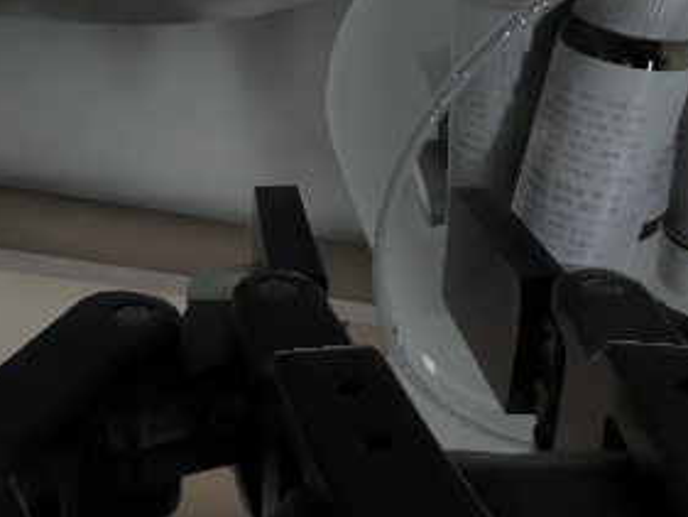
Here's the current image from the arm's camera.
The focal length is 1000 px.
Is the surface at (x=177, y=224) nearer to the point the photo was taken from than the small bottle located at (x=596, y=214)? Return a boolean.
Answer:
False
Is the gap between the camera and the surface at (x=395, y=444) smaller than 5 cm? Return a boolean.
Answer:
False
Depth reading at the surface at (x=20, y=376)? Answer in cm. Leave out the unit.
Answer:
10.4
